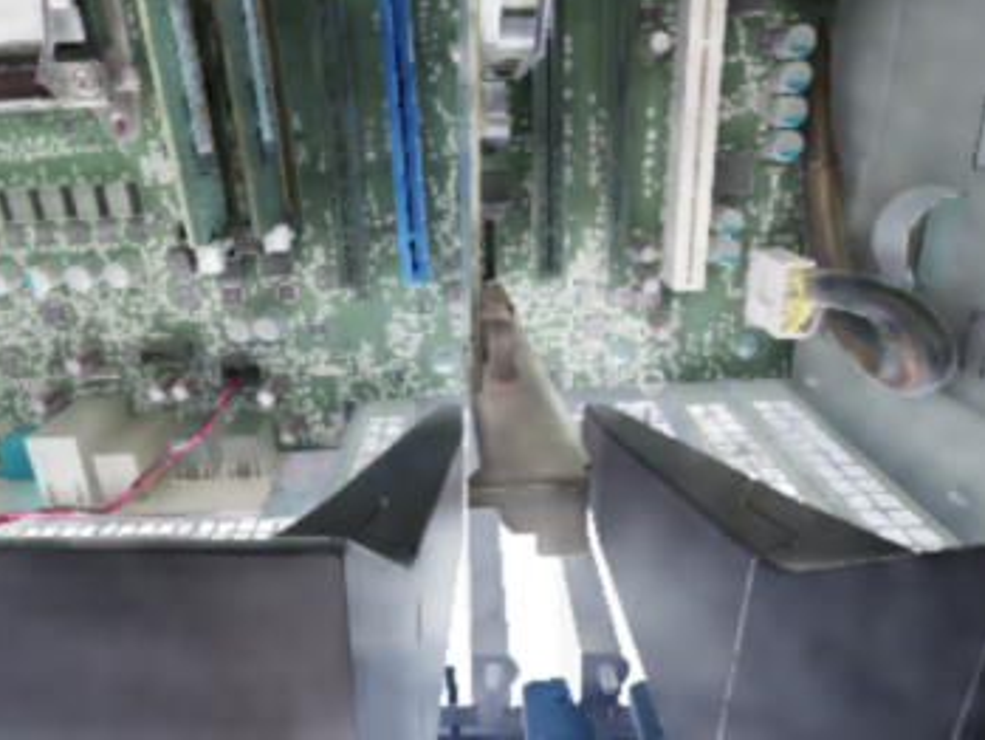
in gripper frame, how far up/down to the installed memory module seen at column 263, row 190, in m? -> It's 0.032 meters up.
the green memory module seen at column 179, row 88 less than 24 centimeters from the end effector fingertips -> Yes
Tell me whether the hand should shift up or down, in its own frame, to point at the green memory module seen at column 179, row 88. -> It's up in the gripper's frame.
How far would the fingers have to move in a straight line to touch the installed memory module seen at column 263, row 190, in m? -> I estimate 0.103 meters.
